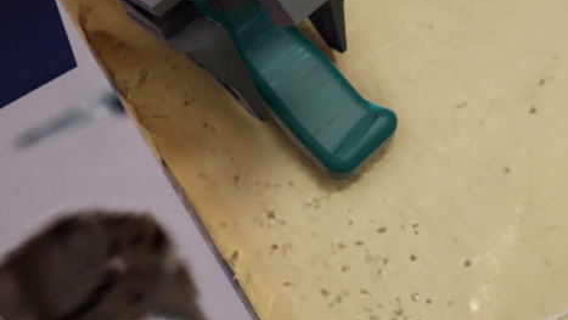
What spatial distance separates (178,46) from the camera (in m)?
0.684

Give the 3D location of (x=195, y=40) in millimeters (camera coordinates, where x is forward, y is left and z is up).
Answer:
(682, 39, 53)

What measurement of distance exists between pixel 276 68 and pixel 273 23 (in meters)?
0.024

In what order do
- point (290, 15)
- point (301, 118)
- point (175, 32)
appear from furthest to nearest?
1. point (301, 118)
2. point (175, 32)
3. point (290, 15)

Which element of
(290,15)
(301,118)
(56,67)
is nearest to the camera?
(290,15)

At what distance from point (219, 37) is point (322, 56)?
8.5cm

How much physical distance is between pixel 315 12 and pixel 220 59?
0.082m

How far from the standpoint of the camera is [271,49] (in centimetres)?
75.0

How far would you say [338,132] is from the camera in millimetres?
737

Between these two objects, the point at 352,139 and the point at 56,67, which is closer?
the point at 352,139

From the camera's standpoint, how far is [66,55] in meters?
1.534

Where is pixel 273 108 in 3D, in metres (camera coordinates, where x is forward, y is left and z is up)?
(0.744, 0.005, 0.025)

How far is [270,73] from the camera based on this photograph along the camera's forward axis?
2.447 ft

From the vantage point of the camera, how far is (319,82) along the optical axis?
2.443 feet

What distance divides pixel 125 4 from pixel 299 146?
110 millimetres

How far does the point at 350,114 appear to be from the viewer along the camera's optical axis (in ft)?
2.426

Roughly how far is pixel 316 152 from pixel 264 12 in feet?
0.250

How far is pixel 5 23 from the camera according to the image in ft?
4.594

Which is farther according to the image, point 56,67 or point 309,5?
point 56,67

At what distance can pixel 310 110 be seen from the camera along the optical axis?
740mm

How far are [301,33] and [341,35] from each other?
22mm

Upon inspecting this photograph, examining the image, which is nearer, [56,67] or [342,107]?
[342,107]

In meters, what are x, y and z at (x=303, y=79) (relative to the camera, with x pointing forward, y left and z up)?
(0.745, -0.009, 0.039)
